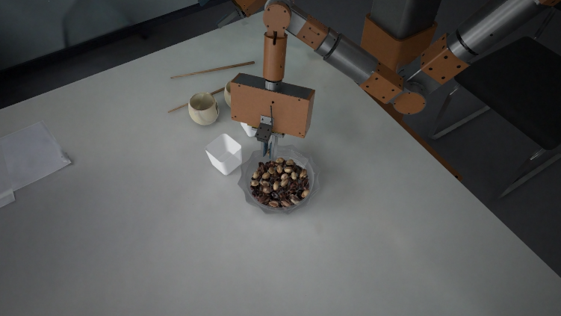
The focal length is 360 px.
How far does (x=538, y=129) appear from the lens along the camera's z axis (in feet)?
4.181

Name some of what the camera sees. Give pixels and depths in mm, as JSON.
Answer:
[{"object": "chair", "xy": [521, 65], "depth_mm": 1461}, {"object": "cream ceramic cup", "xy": [207, 105], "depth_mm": 978}, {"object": "loose sheet", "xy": [33, 157], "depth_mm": 906}, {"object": "plastic cup", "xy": [225, 146], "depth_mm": 883}, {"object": "clear bowl", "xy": [250, 168], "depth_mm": 826}]

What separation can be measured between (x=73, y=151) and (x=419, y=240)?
0.851 m

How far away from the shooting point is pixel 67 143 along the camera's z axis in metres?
0.930

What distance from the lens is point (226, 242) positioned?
0.763m

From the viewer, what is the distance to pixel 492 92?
138.0cm

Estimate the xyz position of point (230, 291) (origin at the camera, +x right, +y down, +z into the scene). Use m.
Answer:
(-0.098, 0.261, 0.704)

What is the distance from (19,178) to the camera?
0.870 meters

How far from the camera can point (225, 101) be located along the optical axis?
3.278 ft

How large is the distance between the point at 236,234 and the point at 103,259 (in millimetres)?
278

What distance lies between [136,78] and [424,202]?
2.812ft

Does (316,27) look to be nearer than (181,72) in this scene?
Yes

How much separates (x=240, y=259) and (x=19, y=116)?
2.453 feet

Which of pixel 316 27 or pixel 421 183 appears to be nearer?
pixel 316 27

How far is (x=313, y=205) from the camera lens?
0.807m

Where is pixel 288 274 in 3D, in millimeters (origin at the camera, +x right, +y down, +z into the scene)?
(16, 233, 721)

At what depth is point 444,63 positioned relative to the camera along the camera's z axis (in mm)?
656

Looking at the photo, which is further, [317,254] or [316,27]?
[317,254]
